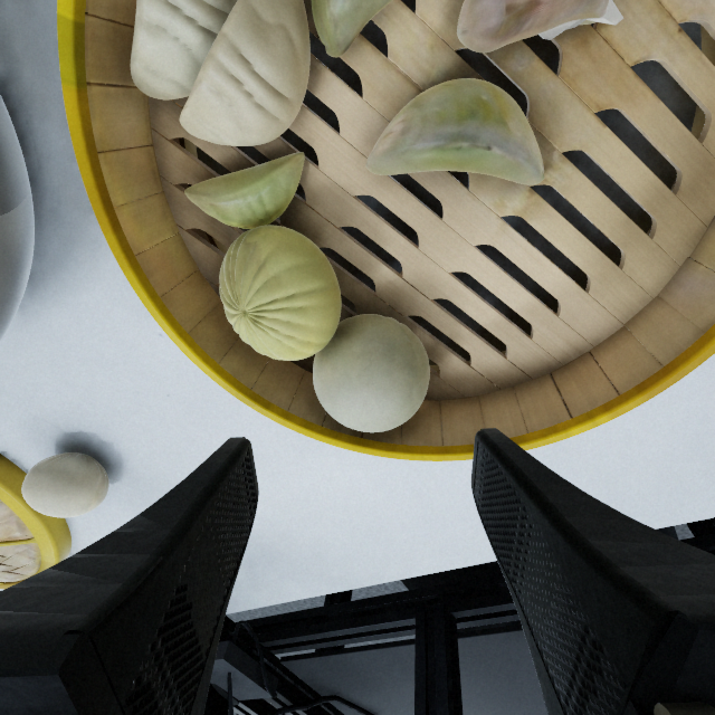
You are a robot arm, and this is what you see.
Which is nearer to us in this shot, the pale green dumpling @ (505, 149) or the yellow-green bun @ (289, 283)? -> the pale green dumpling
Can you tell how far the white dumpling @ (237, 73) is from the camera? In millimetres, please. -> 118mm
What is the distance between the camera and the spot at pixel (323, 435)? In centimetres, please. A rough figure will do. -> 17cm
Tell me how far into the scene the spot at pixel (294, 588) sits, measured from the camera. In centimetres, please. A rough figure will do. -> 36cm
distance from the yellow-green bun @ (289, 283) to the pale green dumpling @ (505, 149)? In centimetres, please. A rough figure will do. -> 8cm
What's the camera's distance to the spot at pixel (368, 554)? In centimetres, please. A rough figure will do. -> 32cm
